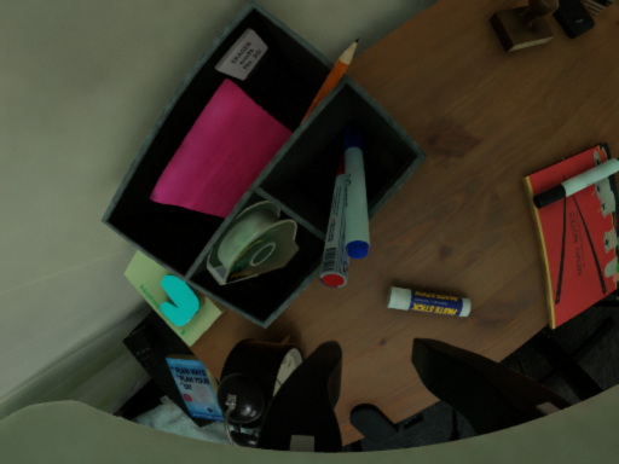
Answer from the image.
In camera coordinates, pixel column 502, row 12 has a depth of 7.6 in.
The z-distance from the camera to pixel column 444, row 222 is 10.3 in.
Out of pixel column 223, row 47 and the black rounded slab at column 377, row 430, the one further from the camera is the black rounded slab at column 377, row 430.
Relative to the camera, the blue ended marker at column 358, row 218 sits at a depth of 7.2 in.
